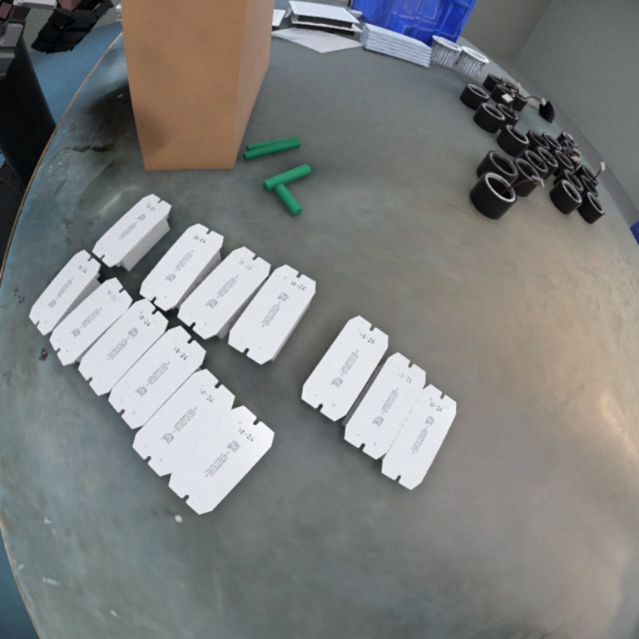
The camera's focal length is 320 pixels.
More than 200 mm between the camera and the white component at <131, 235>? Answer: Yes
The flat rectangular slab at <314, 27> further away than the black hollow cylinder at <566, 199>? Answer: Yes
What depth would a depth sensor at the camera report for the surface at <131, 53>? Report lengths in millimeters. Tell me briefly. Answer: Maybe 175 mm.
is the surface at <88, 411> nearer to camera compared to the surface at <35, 226> Answer: Yes
nearer the camera? the surface at <280, 603> or the surface at <541, 542>
Tell me briefly. Answer: The surface at <280, 603>, by the look of it.
Tell me the distance from the camera to the surface at <608, 395>. Report lengths in millimeters. Tell me briefly. Answer: About 319 mm from the camera.
